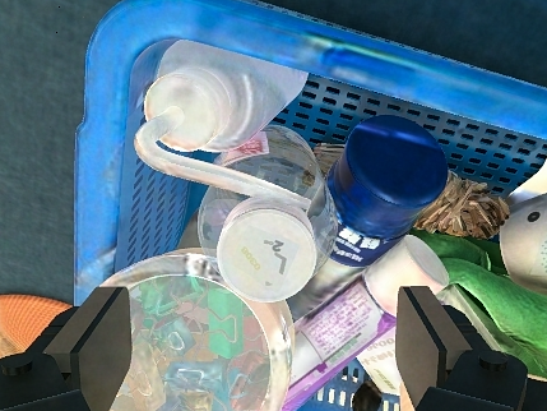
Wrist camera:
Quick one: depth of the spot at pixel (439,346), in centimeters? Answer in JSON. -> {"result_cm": 11.4}
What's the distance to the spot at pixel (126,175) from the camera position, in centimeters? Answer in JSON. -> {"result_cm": 26.8}
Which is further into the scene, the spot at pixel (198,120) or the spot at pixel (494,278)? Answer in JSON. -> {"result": "spot at pixel (494,278)"}
